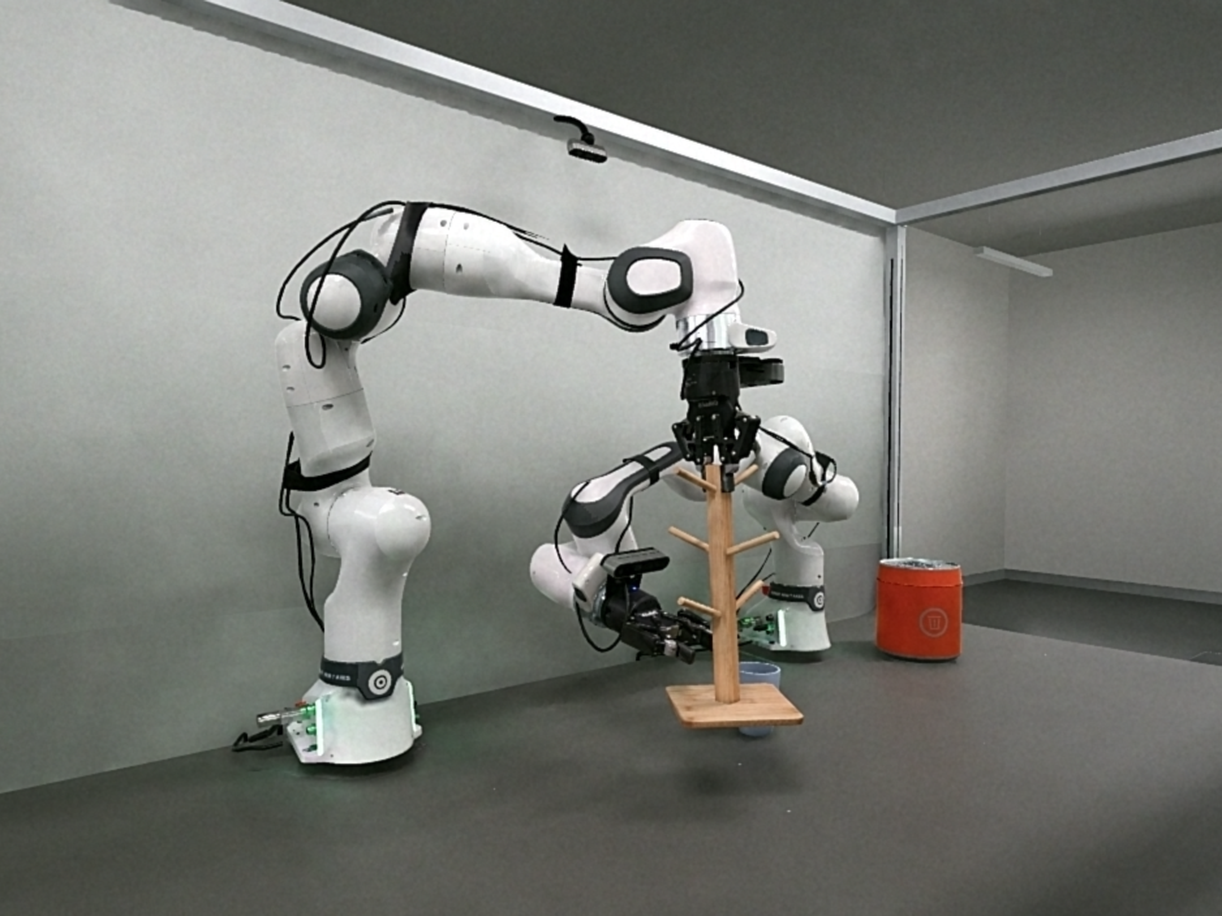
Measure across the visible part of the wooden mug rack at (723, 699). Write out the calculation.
Real span ≈ 30.5 cm
Edges: (728, 492), (735, 726)
Apparent span = √((735 - 728)² + (726 - 492)²) = 234 px
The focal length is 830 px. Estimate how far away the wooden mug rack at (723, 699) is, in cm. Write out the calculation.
Distance = focal length · real span / apparent span = 830 · 30.5 / 234 = 108.2 cm
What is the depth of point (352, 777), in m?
1.167
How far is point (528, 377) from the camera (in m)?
1.662
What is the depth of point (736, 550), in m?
1.105
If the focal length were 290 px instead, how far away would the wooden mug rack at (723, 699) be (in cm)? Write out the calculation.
Distance = focal length · real span / apparent span = 290 · 30.5 / 234 = 37.8 cm
